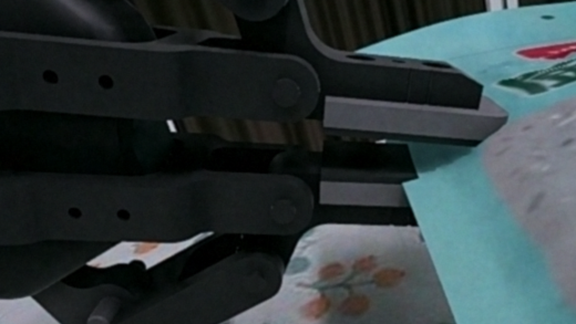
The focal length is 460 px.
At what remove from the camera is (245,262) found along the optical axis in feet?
0.335

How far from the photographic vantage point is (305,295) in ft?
0.941

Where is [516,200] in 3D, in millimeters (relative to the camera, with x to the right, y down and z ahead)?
(36, 6, 67)

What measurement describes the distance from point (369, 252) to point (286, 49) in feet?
0.783

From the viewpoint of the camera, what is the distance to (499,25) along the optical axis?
0.185 metres

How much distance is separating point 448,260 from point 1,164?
0.086 m

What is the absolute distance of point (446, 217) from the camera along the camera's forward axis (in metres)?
0.076

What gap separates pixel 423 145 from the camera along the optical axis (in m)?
0.107

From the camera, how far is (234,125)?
74.8 centimetres

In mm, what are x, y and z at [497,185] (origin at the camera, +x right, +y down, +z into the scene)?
(36, 4, 74)

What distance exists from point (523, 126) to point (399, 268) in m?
0.212

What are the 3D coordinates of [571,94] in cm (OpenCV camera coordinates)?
(5.7, -1.3, 8.6)

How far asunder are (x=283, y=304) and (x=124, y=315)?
18.5 cm

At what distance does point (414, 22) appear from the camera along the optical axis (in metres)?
0.812

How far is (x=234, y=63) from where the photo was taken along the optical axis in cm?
8.7

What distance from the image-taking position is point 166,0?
2.222 feet

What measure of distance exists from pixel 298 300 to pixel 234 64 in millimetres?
224

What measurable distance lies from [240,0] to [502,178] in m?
0.054
